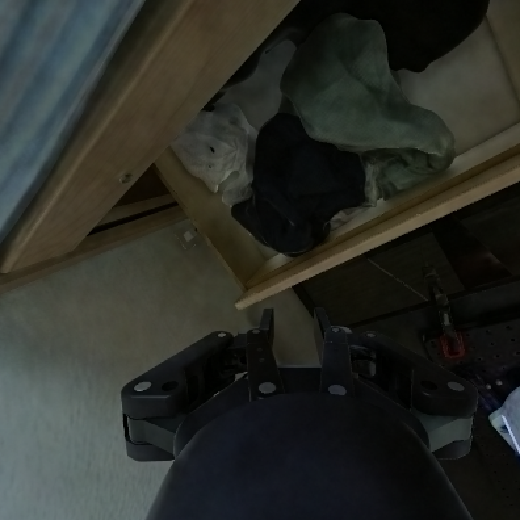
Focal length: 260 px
Prompt: How far forward along the tool axis does the grey-green clothing at (336,107) sit relative to the gripper's fingertips?
Response: Around 0.225m

Prompt: Quick one: lateral offset from the jaws to the dark navy clothing at (286,213)?
Response: 0.006m left

Prompt: From the wrist camera's point of view, how high or low is the point at (45,180) relative to the gripper's aim?
Response: 0.116m up

Prompt: For pointing straight at the point at (302,171), is the needed shift up or down in the camera frame?
Response: Up

Prompt: how far till the fingertips are even with the dark navy clothing at (286,213)
Response: Around 0.278m

Prompt: the point at (370,62) less than 0.87m from the end effector fingertips
Response: Yes

Prompt: lateral offset of the grey-green clothing at (336,107) from the gripper fingers?
Response: 0.066m right

Prompt: How far above or below the gripper's pointing line is the dark navy clothing at (286,213) in the wrist camera image?
Response: 0.081m up

